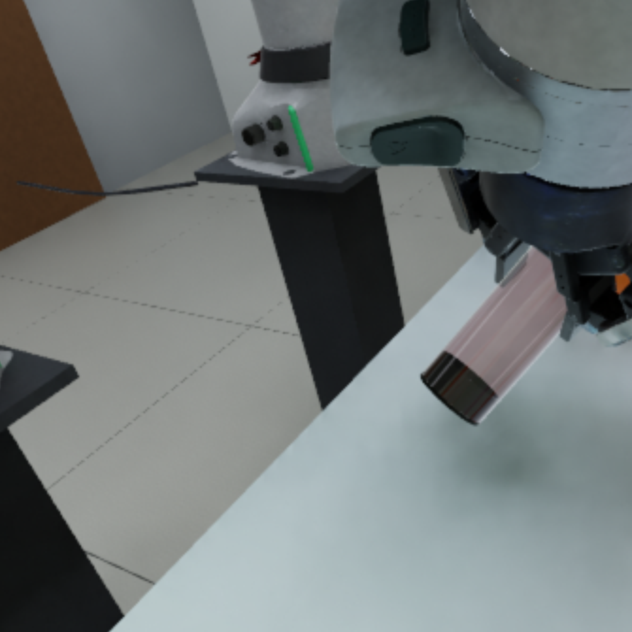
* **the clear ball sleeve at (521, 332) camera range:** 38 centimeters
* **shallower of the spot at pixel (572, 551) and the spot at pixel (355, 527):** the spot at pixel (572, 551)
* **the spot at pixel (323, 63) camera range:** 81 centimeters
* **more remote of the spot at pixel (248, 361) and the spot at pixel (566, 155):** the spot at pixel (248, 361)
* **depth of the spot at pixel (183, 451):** 170 centimeters
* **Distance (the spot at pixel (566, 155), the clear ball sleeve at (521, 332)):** 18 centimeters
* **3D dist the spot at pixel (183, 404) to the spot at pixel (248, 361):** 21 centimeters
